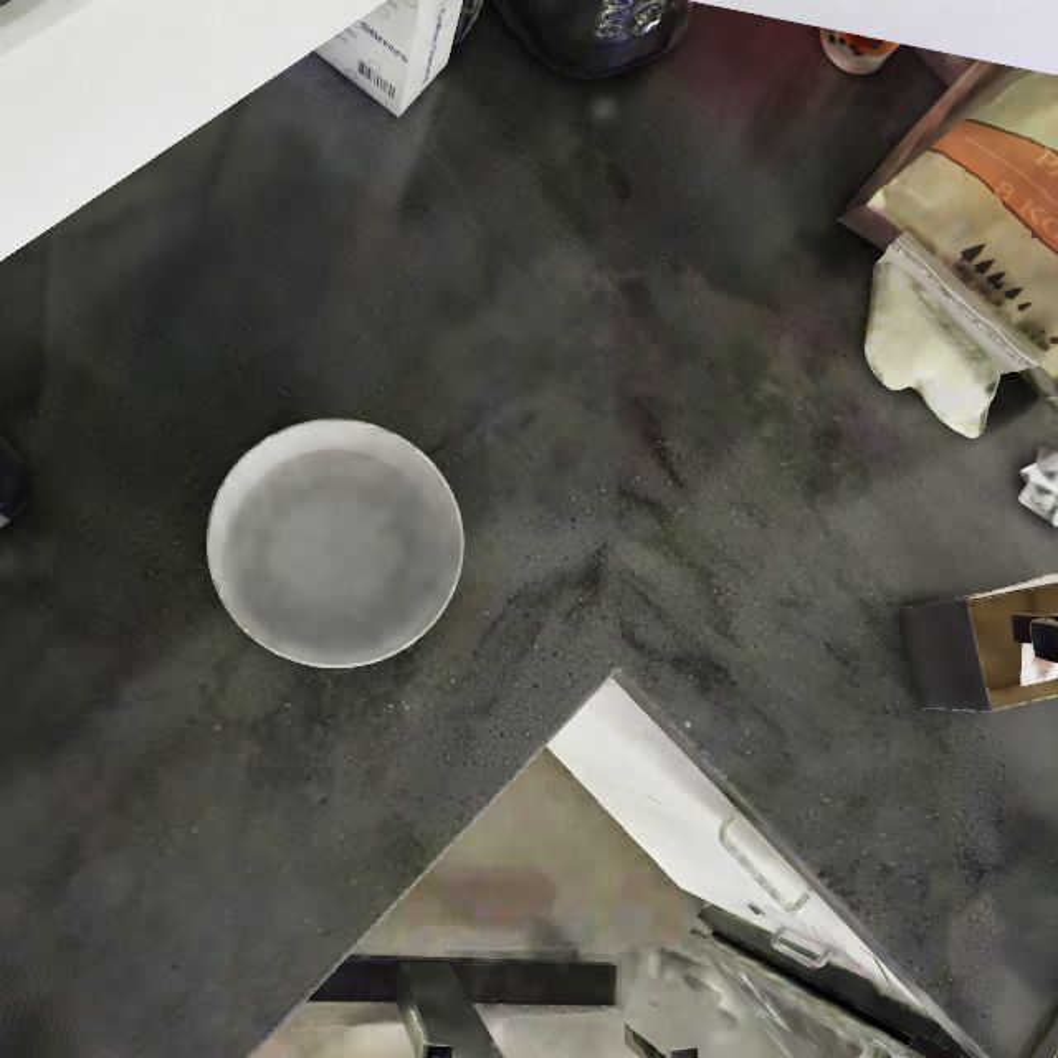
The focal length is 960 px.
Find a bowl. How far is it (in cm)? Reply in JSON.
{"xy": [331, 534], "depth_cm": 71.4}
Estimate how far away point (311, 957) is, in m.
0.67
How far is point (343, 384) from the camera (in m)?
0.74
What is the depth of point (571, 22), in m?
0.78
